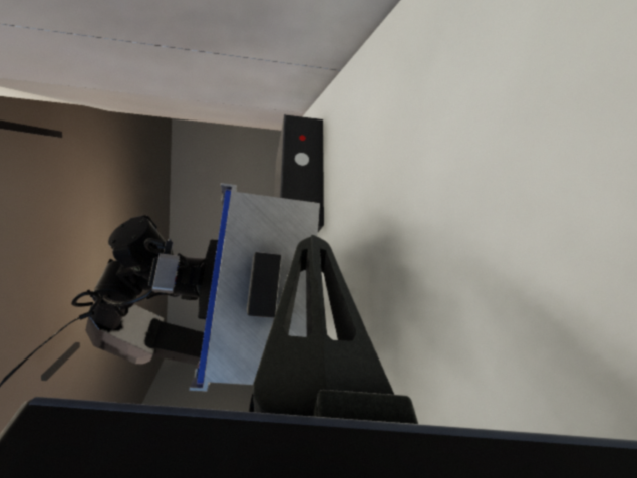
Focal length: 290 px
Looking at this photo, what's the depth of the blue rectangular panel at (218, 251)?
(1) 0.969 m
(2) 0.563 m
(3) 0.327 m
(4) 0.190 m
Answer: 4
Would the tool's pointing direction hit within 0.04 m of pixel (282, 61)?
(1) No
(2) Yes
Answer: 1
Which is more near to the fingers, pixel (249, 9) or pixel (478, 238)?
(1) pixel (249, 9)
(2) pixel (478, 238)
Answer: 2
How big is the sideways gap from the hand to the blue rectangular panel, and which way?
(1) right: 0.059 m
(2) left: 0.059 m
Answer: 2
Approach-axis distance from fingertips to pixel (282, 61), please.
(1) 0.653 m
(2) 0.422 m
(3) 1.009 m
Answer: 2
